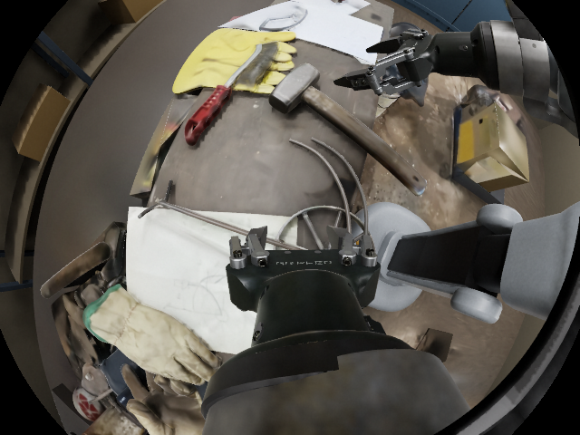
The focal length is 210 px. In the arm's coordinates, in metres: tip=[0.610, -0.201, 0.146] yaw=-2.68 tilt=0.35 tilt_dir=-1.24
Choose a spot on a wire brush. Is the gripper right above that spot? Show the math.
Wire brush: at (265, 53)
Going straight down, the gripper lands at: (292, 228)
Gap right in the picture: about -0.048 m
Gap up in the picture: about 0.324 m
Picture right, in the arm's axes = (cos(yaw), sin(yaw)) = (cos(-2.68), sin(-2.68)) = (-0.895, -0.445)
Picture up, in the arm's axes = (-sin(yaw), cos(yaw)) = (0.445, -0.895)
Move = gap right * picture right + gap up * picture up = -0.048 * (-0.895, -0.445) + 0.324 * (0.445, -0.895) = (0.187, -0.269) m
Goal = tip + move = (0.610, -0.201) + (0.187, -0.269) = (0.797, -0.470) m
Length of the move = sqrt(0.187^2 + (-0.269)^2) = 0.328 m
Lined up (within 0.02 m)? 0.328 >= 0.02, so no
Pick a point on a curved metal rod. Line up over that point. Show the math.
Curved metal rod: at (318, 154)
Going straight down, the gripper lands at: (292, 228)
Gap right in the picture: about 0.042 m
Gap up in the picture: about 0.113 m
Picture right, in the arm's axes = (cos(yaw), sin(yaw)) = (cos(-2.68), sin(-2.68)) = (-0.895, -0.445)
Picture up, in the arm's axes = (-sin(yaw), cos(yaw)) = (0.445, -0.895)
Move = gap right * picture right + gap up * picture up = 0.042 * (-0.895, -0.445) + 0.113 * (0.445, -0.895) = (0.013, -0.120) m
Goal = tip + move = (0.610, -0.201) + (0.013, -0.120) = (0.623, -0.321) m
Length of the move = sqrt(0.013^2 + (-0.120)^2) = 0.121 m
Lined up already (within 0.02 m)? 0.121 >= 0.02, so no
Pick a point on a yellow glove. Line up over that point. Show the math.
Yellow glove: at (229, 54)
Going straight down, the gripper lands at: (292, 228)
Gap right in the picture: about -0.121 m
Gap up in the picture: about 0.335 m
Picture right, in the arm's axes = (cos(yaw), sin(yaw)) = (cos(-2.68), sin(-2.68)) = (-0.895, -0.445)
Picture up, in the arm's axes = (-sin(yaw), cos(yaw)) = (0.445, -0.895)
Move = gap right * picture right + gap up * picture up = -0.121 * (-0.895, -0.445) + 0.335 * (0.445, -0.895) = (0.257, -0.246) m
Goal = tip + move = (0.610, -0.201) + (0.257, -0.246) = (0.867, -0.447) m
Length of the move = sqrt(0.257^2 + (-0.246)^2) = 0.356 m
Lined up already (within 0.02 m)? 0.356 >= 0.02, so no
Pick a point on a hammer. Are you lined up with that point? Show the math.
Hammer: at (344, 122)
Going straight down, the gripper lands at: (292, 228)
Gap right in the picture: about 0.085 m
Gap up in the picture: about 0.167 m
Picture right, in the arm's axes = (cos(yaw), sin(yaw)) = (cos(-2.68), sin(-2.68)) = (-0.895, -0.445)
Picture up, in the arm's axes = (-sin(yaw), cos(yaw)) = (0.445, -0.895)
Move = gap right * picture right + gap up * picture up = 0.085 * (-0.895, -0.445) + 0.167 * (0.445, -0.895) = (-0.002, -0.187) m
Goal = tip + move = (0.610, -0.201) + (-0.002, -0.187) = (0.608, -0.388) m
Length of the move = sqrt((-0.002)^2 + (-0.187)^2) = 0.187 m
Lined up (within 0.02 m)? 0.187 >= 0.02, so no
